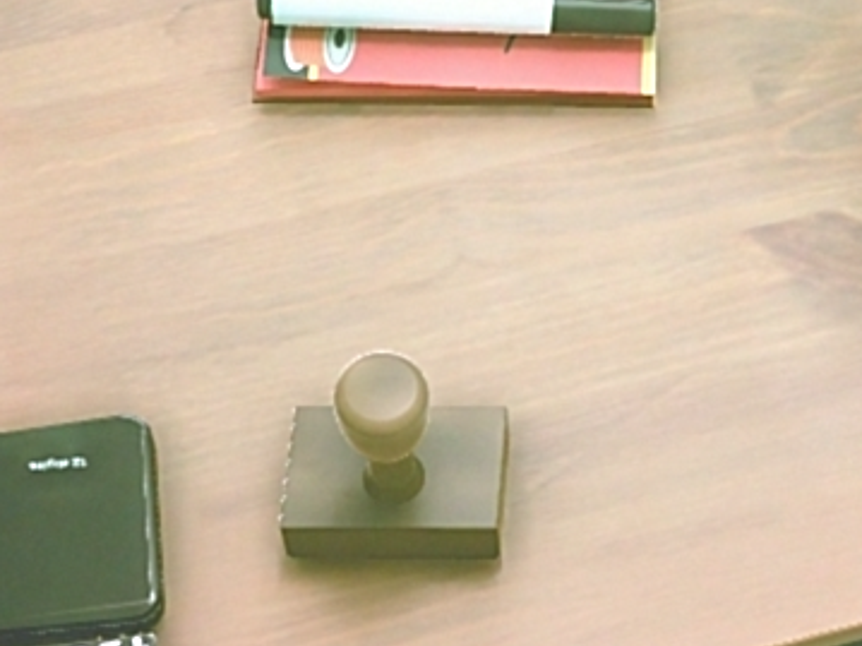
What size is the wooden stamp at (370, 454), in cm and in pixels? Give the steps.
Physical span: about 6.5 cm
Endpoints: (288, 452), (508, 459)
Apparent span = sqrt((508 - 288)^2 + (459 - 452)^2) = 220 px
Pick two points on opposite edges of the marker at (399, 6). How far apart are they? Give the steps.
Physical span: about 9.6 cm
Endpoints: (254, 0), (549, 13)
Apparent span = sqrt((549 - 254)^2 + (13 - 0)^2) = 295 px
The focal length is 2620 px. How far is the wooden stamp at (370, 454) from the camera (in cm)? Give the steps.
Distance = focal length * physical span / apparent span = 2620 * 6.5 / 220 = 77.4 cm
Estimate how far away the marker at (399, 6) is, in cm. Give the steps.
Distance = focal length * physical span / apparent span = 2620 * 9.6 / 295 = 85.3 cm
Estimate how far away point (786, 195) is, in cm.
84.6
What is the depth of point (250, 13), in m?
0.889
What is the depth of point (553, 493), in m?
0.785
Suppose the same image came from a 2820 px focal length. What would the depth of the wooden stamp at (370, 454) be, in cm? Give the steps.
Distance = focal length * physical span / apparent span = 2820 * 6.5 / 220 = 83.3 cm
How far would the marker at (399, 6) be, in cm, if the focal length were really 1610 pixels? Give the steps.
Distance = focal length * physical span / apparent span = 1610 * 9.6 / 295 = 52.4 cm
